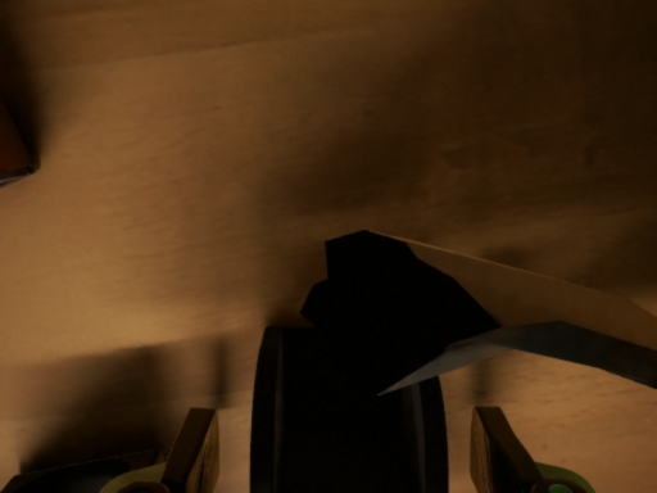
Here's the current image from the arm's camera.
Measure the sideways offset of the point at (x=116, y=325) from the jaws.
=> Left: 65 mm.
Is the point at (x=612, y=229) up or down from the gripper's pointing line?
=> Up.
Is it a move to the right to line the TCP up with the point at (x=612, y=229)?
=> Yes.
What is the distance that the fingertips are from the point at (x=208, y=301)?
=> 53 mm.
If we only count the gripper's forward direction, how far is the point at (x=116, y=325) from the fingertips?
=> 7 mm.
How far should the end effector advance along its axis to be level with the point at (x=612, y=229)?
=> 10 mm.
